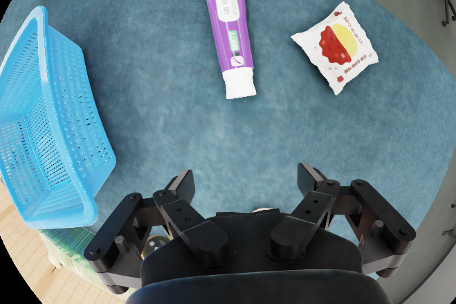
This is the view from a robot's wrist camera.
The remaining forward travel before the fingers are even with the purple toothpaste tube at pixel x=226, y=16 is 49 millimetres.
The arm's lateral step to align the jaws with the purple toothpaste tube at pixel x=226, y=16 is 19 millimetres left.
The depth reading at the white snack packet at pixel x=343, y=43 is 182 millimetres.
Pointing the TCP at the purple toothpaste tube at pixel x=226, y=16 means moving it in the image up.
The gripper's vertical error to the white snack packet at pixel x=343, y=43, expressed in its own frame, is 132 millimetres up.
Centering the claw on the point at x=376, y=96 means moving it 192 millimetres right and 72 millimetres up.
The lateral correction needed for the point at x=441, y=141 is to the right.
